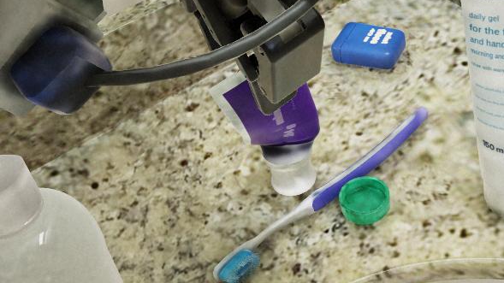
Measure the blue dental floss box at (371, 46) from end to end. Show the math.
Real span ≈ 5.4 cm
Endpoints: (334, 40), (402, 51)
Span in pixels = √((402 - 334)² + (51 - 40)²) = 69 px
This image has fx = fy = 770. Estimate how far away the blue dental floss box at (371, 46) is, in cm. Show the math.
Depth = focal length × real span / span in pixels = 770 × 5.4 / 69 = 60.3 cm
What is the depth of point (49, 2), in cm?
21.1
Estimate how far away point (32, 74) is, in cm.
20.8
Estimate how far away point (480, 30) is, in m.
0.396
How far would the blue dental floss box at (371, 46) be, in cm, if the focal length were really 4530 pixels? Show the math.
Depth = focal length × real span / span in pixels = 4530 × 5.4 / 69 = 354.5 cm
